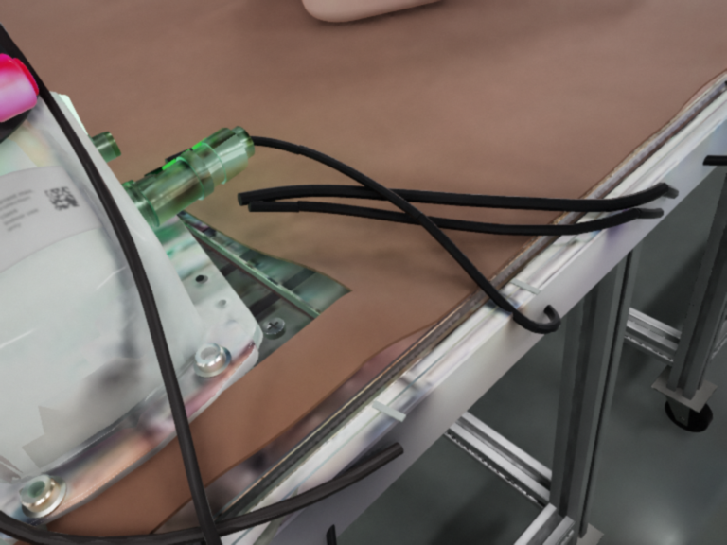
Q1. Guess how far point (404, 226) is from the lens.
A1. 369 mm

Q2. How far off is point (243, 140) from whoever took this picture?
A2. 316 mm

Q3. Judging from the image, how far is point (404, 226) from point (674, 257)?
A3. 1155 mm

Q4. Is point (26, 313) or point (470, 196) the nearer one?
A4. point (26, 313)

Q5. the depth at point (674, 257)?
A5. 1340 mm

Q6. What's the straight distance from point (584, 503) over to point (551, 344)?
A6. 443 mm

Q7. Report the depth value at point (584, 503).
A7. 815 mm

